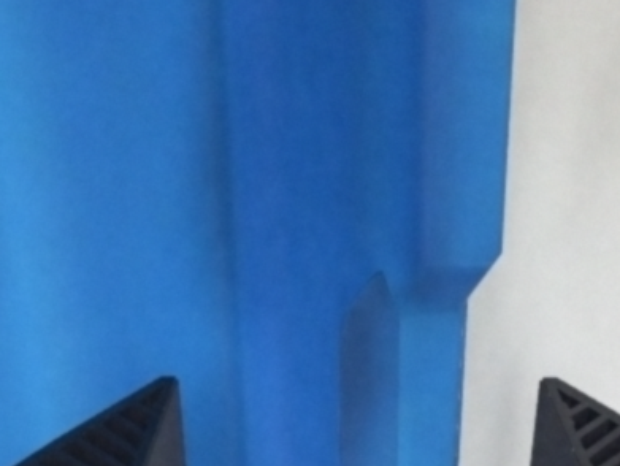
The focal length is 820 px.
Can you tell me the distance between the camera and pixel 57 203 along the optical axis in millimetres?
165

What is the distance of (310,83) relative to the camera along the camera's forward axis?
0.393 feet

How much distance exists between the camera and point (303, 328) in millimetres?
139

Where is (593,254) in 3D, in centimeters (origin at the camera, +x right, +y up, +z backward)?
(6.9, -0.5, -19.6)

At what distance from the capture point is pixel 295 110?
0.12m

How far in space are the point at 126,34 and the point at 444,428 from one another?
0.09m

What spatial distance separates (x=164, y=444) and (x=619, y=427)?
2.75 inches

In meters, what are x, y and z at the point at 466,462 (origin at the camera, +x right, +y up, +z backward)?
(0.042, -0.061, -0.213)

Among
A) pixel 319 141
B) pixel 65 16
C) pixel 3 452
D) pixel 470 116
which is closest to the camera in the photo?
pixel 470 116

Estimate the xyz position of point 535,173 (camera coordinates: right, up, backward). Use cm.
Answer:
(5.2, 1.4, -18.5)

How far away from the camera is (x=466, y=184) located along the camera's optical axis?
0.09m

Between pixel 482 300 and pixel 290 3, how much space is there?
0.10 meters

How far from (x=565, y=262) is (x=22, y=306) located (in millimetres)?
124

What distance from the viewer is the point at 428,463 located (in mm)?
122

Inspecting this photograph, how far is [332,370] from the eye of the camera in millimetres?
133

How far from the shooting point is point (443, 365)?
0.379ft

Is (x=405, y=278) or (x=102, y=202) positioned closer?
(x=405, y=278)

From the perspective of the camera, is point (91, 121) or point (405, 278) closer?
point (405, 278)

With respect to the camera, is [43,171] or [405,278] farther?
[43,171]

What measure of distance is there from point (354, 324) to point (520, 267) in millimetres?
94

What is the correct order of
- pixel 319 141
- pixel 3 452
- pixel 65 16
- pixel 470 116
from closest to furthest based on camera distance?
pixel 470 116, pixel 319 141, pixel 65 16, pixel 3 452

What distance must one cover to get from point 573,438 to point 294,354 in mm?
50

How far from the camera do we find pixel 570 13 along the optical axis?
17.3 centimetres
